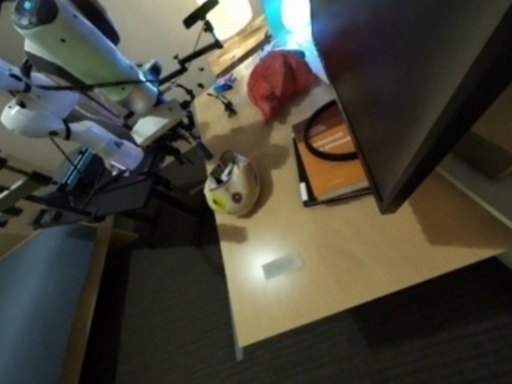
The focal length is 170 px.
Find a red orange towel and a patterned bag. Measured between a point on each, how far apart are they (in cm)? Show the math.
Red orange towel: at (286, 72), depth ≈ 55.1 cm
Patterned bag: at (232, 202), depth ≈ 45.6 cm
Gap across the image ≈ 45.0 cm
Depth gap = 55.1 − 45.6 = 9.5 cm
Total distance = √(gap across the image² + depth gap²) = √(45.0² + 9.5²) = 46.0 cm
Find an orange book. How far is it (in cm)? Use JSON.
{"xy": [326, 177], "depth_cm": 38.1}
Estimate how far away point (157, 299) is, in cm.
145.5
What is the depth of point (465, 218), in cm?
30.5
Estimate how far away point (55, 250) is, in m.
1.269
